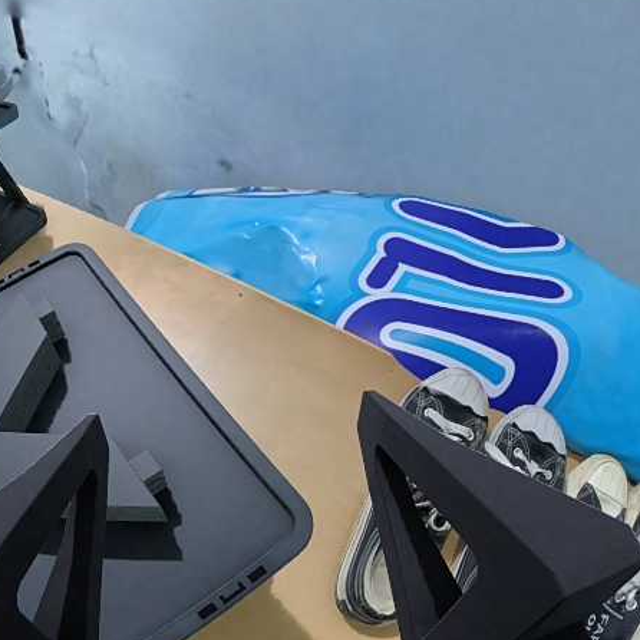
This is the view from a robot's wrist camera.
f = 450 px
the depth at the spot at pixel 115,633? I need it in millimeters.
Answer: 143 mm
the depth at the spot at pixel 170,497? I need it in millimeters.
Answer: 188 mm
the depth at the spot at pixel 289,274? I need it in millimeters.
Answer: 580 mm
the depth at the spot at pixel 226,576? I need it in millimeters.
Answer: 172 mm
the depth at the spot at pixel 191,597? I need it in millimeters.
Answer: 162 mm
